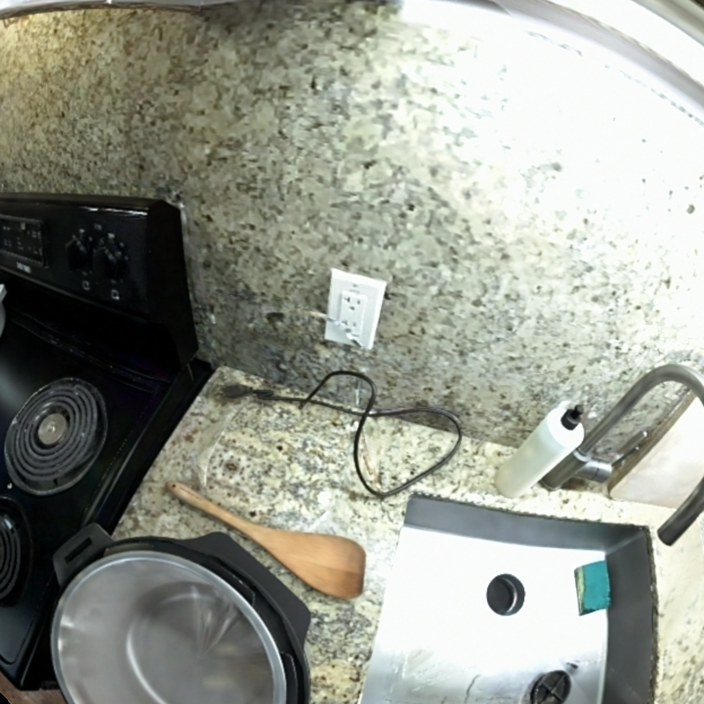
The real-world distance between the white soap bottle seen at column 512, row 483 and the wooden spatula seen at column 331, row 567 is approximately 0.295 meters.
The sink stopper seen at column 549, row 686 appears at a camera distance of 0.352 meters.
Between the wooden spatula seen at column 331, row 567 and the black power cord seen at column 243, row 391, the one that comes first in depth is the wooden spatula.
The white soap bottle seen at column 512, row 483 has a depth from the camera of 0.474 meters.
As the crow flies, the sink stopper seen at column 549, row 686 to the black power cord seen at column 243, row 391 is 0.797 meters.
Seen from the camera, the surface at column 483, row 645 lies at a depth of 0.438 meters.
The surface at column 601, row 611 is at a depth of 0.455 meters.
